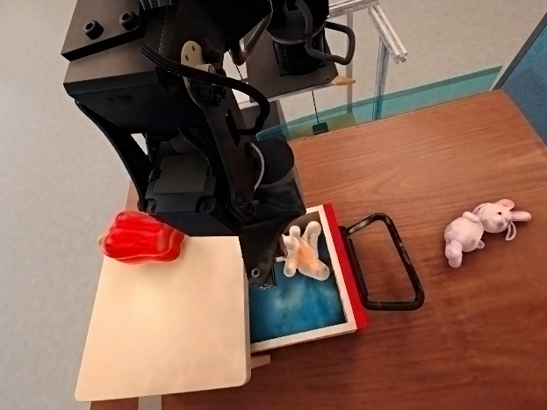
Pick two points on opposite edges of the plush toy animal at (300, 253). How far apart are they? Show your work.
Physical size ≈ 5.0 cm
Endpoints: (295, 225), (304, 274)
Size in pixels = √((304 − 295)² + (274 − 225)²) = 50 px
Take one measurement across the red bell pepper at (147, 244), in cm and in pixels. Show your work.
Physical size ≈ 6.3 cm
Endpoints: (109, 227), (177, 258)
Size in pixels = √((177 − 109)² + (258 − 227)²) = 75 px
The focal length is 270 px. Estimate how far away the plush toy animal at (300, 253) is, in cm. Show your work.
Depth = focal length × physical size / size in pixels = 270 × 5.0 / 50 = 27.0 cm
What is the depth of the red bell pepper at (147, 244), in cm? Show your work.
Depth = focal length × physical size / size in pixels = 270 × 6.3 / 75 = 22.7 cm
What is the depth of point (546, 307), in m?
0.269
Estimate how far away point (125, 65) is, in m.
0.075
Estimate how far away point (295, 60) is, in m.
0.466
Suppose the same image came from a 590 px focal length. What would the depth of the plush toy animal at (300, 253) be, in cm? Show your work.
Depth = focal length × physical size / size in pixels = 590 × 5.0 / 50 = 59.0 cm
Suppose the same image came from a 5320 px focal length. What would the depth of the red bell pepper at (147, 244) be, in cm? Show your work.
Depth = focal length × physical size / size in pixels = 5320 × 6.3 / 75 = 446.9 cm
